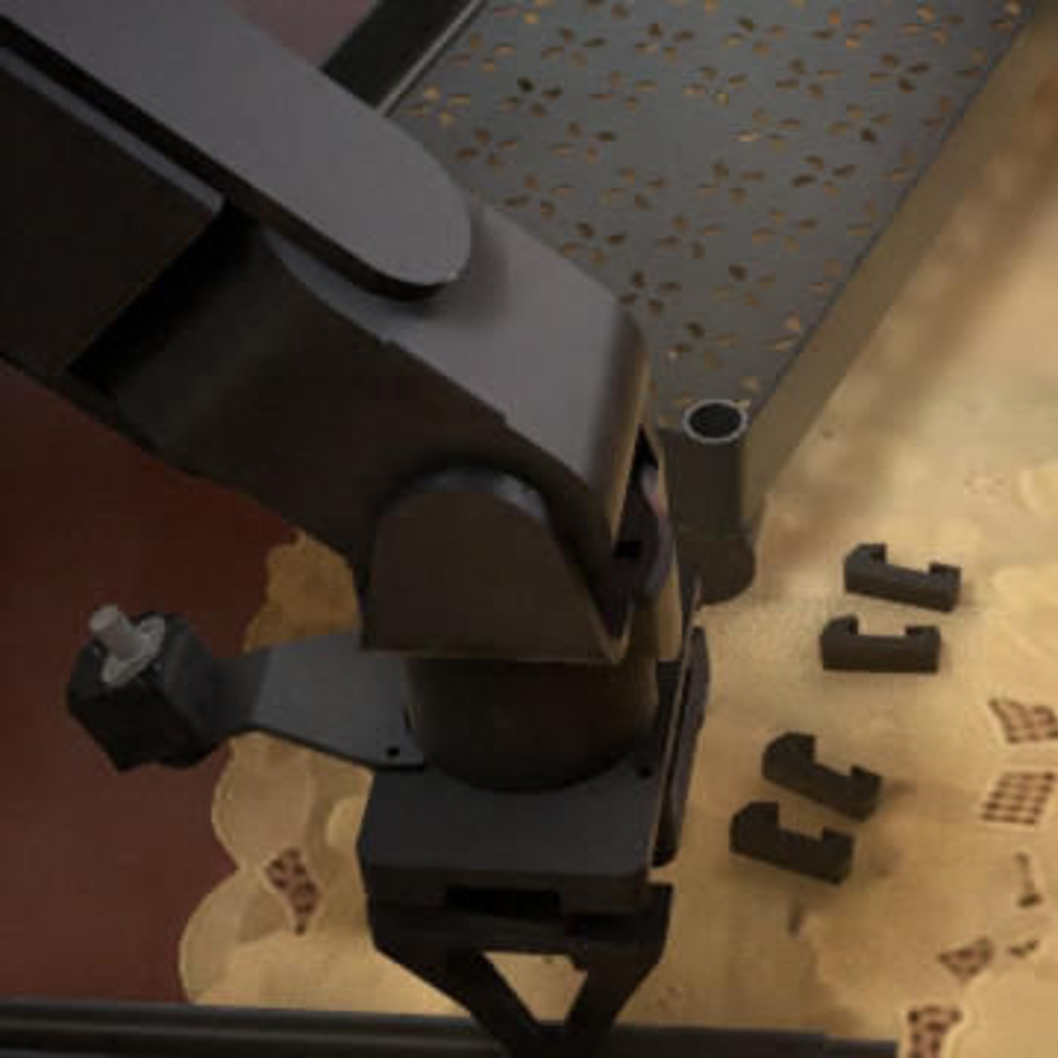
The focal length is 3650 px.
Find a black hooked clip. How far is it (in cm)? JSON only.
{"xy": [874, 656], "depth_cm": 100.2}
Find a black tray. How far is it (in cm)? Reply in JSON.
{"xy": [407, 42], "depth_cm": 114.6}
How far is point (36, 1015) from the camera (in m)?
0.90
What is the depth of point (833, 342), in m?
1.03
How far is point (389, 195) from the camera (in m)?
0.74
